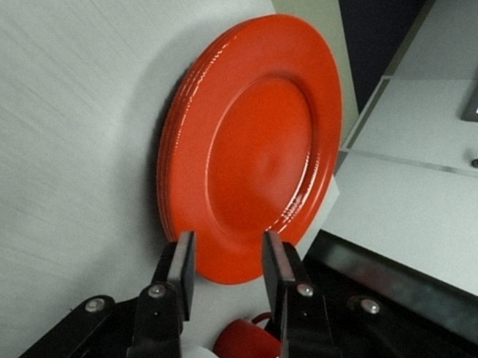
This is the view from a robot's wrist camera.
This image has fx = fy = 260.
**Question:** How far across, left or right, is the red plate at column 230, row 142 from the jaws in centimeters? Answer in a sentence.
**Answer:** The TCP must translate sideways to align with the red plate at column 230, row 142, by 0.3 centimetres right.

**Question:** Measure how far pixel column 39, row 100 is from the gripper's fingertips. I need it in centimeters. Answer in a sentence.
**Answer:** The gap from the gripper tips to pixel column 39, row 100 is around 13.2 centimetres.

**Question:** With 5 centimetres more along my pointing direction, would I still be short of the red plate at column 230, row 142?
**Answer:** Yep.

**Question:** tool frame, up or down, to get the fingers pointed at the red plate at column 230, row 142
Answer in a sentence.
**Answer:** To aim directly at the red plate at column 230, row 142, the end effector must shift, in its own frame, up.

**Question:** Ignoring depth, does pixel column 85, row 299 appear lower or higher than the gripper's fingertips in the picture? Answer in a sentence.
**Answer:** Pixel column 85, row 299 is lower in the picture.

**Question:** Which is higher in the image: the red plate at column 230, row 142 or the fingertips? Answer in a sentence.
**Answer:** The red plate at column 230, row 142 is higher in the image.

